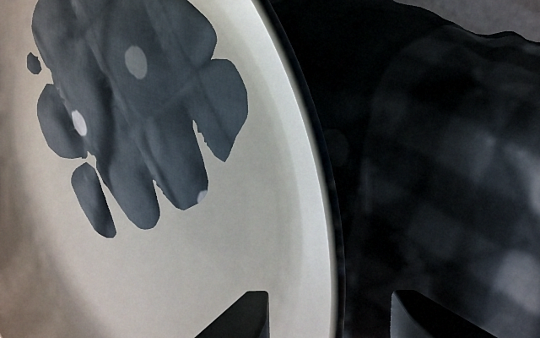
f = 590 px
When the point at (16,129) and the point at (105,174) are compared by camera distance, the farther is the point at (16,129).
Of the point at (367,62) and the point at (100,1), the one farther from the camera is the point at (100,1).
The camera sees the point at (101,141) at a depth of 8 inches.
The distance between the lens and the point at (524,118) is 5 inches.
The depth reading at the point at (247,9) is 5 inches.
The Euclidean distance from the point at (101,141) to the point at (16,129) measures 2 inches.
